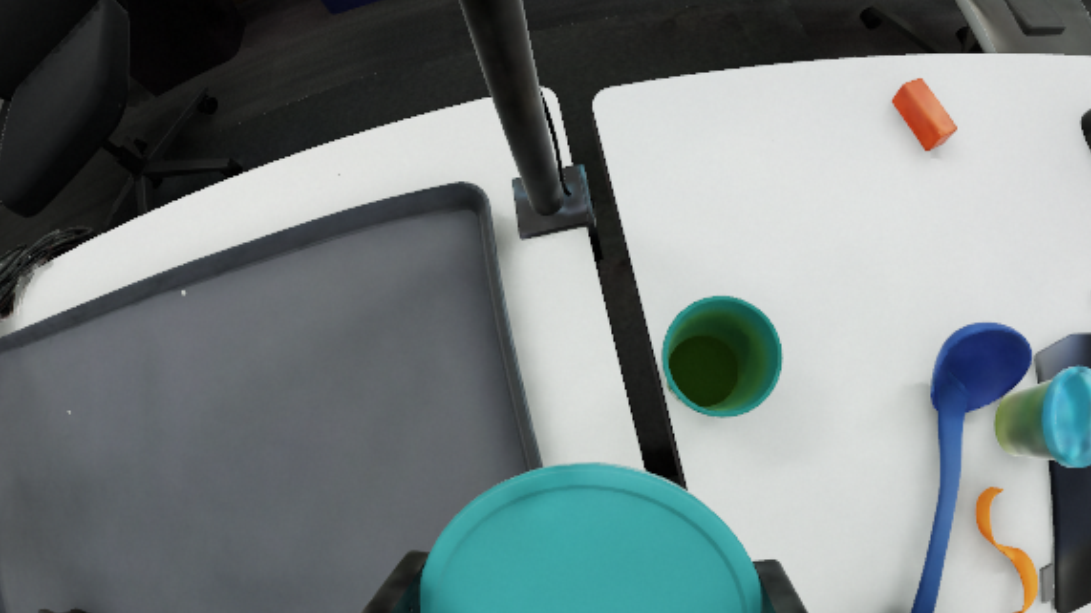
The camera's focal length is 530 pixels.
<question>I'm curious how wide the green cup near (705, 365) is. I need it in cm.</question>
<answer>6.7 cm.</answer>
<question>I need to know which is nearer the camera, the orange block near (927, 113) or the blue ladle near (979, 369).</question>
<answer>The blue ladle.</answer>
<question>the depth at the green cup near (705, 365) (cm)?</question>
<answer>34.8 cm.</answer>
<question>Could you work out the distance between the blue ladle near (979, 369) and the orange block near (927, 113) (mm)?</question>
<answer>215 mm.</answer>
